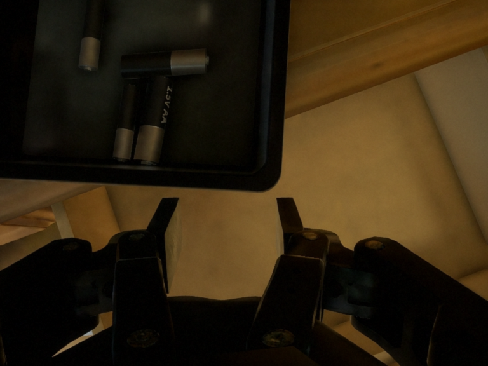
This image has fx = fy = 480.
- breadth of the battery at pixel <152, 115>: 0.014 metres
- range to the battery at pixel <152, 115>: 0.264 metres
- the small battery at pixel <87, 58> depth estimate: 0.272 metres
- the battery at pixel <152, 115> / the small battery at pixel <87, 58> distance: 0.052 metres
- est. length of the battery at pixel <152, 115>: 0.051 metres
